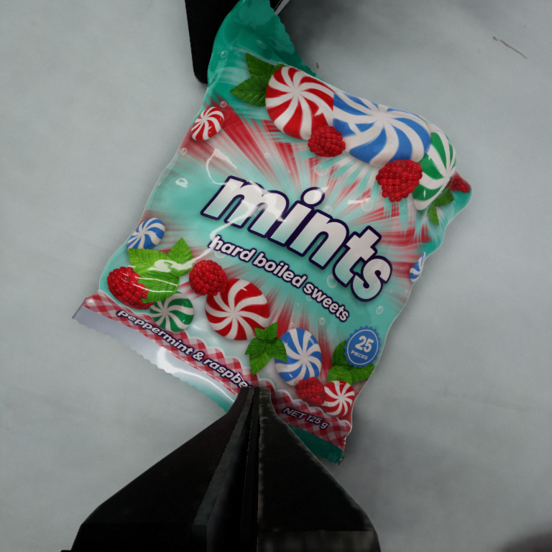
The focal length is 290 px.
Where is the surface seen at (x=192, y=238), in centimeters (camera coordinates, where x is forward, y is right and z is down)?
(11.6, -3.4, -1.5)

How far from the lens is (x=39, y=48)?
12.7 cm

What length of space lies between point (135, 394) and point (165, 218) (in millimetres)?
78

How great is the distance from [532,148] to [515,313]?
100 mm

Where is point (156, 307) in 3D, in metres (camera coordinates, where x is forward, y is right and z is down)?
(0.117, -0.048, 0.013)

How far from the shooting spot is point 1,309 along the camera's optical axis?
0.391 ft

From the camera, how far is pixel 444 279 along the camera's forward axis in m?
0.16

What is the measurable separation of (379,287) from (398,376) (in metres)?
0.05

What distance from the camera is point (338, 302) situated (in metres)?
0.13

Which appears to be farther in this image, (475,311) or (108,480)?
(475,311)

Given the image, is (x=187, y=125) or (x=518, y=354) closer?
(x=187, y=125)

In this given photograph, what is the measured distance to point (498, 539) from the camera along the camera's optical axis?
0.16 meters

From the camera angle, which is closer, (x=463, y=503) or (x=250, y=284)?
(x=250, y=284)

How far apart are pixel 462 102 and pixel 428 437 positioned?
0.19 metres

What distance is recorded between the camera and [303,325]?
0.13 metres

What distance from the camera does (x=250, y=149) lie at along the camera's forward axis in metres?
0.12

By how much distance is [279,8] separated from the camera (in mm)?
134
